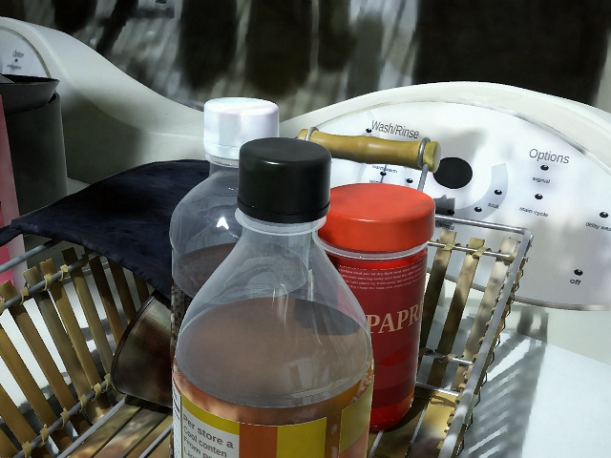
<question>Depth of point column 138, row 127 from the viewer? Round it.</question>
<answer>31 in</answer>
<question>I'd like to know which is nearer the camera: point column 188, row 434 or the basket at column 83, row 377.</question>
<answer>Point column 188, row 434</answer>
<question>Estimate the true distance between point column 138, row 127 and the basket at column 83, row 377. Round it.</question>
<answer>17 in</answer>
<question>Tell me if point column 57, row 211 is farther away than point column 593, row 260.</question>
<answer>No</answer>
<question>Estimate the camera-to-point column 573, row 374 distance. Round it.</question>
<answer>18 in</answer>
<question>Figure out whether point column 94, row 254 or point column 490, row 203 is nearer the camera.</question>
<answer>Point column 94, row 254</answer>
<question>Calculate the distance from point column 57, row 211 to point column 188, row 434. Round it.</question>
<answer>8 in</answer>
